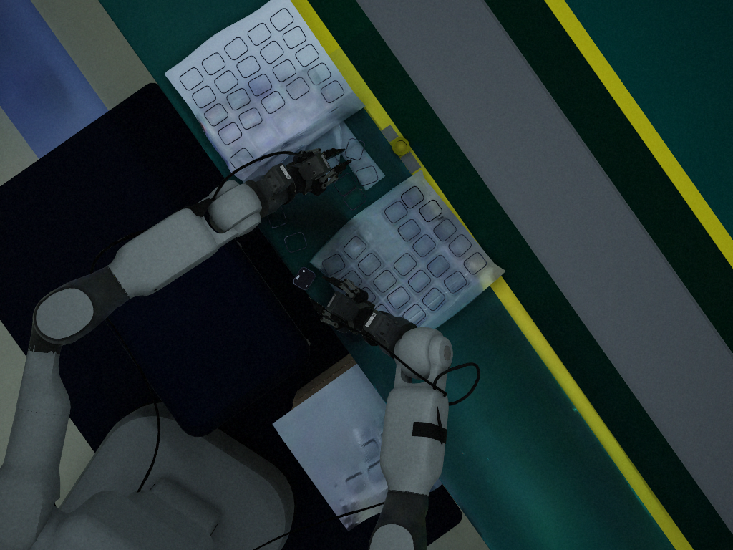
measured distance the surface at 346,398 to the surface at 23,387 = 2.3 feet
estimated depth of the white rectangular sheet at 374,225 = 5.8 feet
distance from camera to the surface at 240,473 = 7.4 feet
the surface at 346,398 depth estimate = 6.0 feet
estimated depth of the surface at 439,153 = 5.9 feet
camera depth of the surface at 515,309 = 5.9 feet
distance from the white rectangular sheet at 374,225 to the surface at 439,153 = 0.7 feet
Distance (the surface at 175,436, the surface at 515,309) = 3.4 feet
